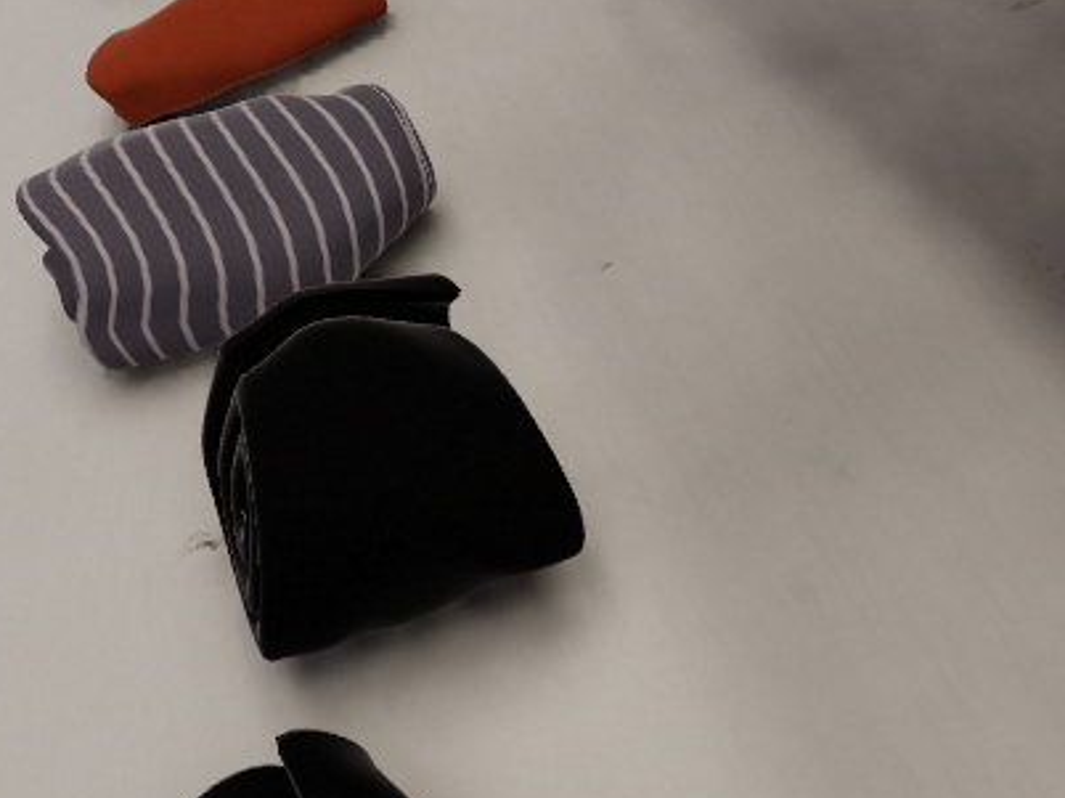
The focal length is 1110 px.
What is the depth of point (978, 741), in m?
0.185
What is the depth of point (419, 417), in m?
0.198
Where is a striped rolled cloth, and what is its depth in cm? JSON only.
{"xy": [152, 216], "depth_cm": 28.7}
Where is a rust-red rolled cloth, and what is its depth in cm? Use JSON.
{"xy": [144, 75], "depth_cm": 37.4}
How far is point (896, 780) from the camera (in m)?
0.185
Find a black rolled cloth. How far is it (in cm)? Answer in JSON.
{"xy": [308, 414], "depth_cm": 20.1}
